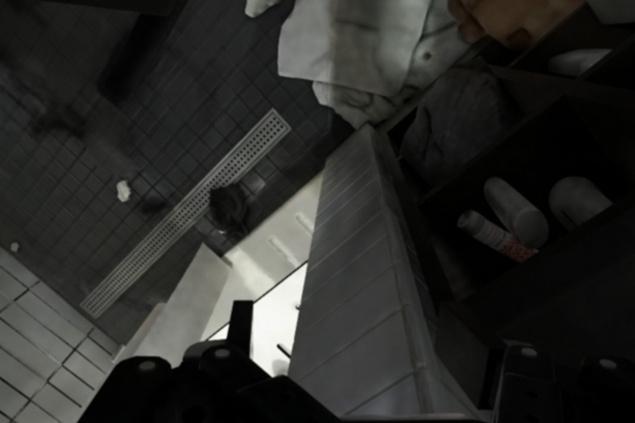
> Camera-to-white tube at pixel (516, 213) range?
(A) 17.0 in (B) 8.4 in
A
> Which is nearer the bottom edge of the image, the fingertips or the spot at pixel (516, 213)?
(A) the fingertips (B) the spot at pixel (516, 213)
A
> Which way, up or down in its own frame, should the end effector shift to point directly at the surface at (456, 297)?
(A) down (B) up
A
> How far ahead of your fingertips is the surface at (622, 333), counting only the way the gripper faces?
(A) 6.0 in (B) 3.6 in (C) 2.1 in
B
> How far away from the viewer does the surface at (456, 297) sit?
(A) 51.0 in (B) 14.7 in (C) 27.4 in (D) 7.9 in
B
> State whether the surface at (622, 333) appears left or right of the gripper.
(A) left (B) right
B
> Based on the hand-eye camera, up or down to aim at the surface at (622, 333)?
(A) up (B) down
B
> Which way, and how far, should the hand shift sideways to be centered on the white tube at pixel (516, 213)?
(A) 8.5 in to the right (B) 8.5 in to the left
A
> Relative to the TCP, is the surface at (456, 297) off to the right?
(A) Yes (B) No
A
